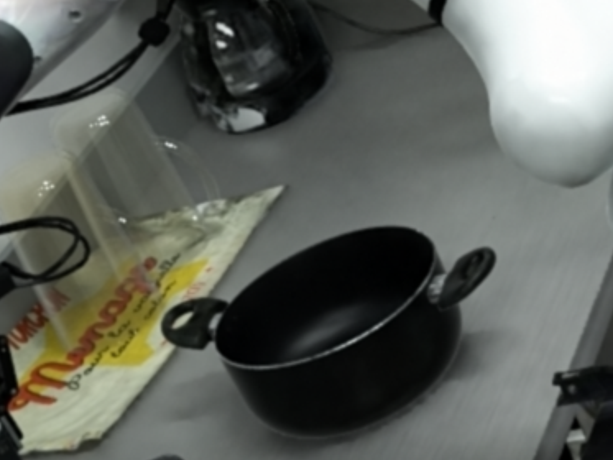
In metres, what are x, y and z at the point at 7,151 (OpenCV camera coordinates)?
(-0.365, -0.095, 2.685)

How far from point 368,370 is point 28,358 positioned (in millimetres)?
629

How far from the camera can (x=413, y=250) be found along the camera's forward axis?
223.5 cm

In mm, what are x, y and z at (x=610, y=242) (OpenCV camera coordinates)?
(317, 13, 2238)

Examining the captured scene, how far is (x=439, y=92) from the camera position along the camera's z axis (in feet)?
9.09

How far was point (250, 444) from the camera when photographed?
86.23 inches

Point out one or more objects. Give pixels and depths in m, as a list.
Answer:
- black pot (342,329): 2.303 m

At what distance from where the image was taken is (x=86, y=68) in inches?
112.84

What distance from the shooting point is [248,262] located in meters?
2.57

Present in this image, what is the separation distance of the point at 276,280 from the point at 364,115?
579 mm

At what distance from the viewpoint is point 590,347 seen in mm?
2117

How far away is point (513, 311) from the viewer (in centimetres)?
219.8

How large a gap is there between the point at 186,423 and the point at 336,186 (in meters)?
0.48

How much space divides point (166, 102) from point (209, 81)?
6.6 centimetres

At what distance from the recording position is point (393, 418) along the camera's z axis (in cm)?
211.5
